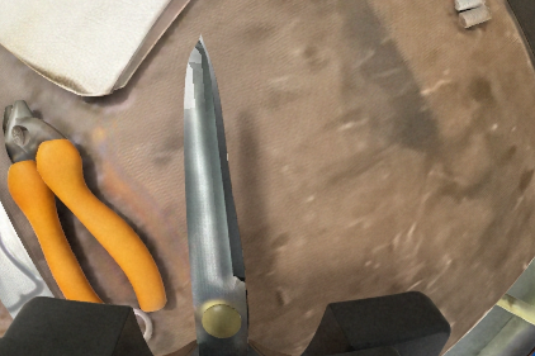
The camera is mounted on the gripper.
Aligning the fingers with the orange pliers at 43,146, as seen in the wrist camera, takes a vertical move of 4 inches up.
Viewed through the wrist-mounted camera, the chalk at 476,14 is displaced vertically from the gripper's boresight by 7 inches up.
The remaining forward travel before the fingers are even with the chalk at 476,14 is 4 inches.
The side offset from the fingertips to the metal ruler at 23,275 works out to 5 inches to the left.
The approach depth from the fingertips to the orange pliers is about 2 inches.
For alignment with the chalk at 476,14, the direction of travel is right.
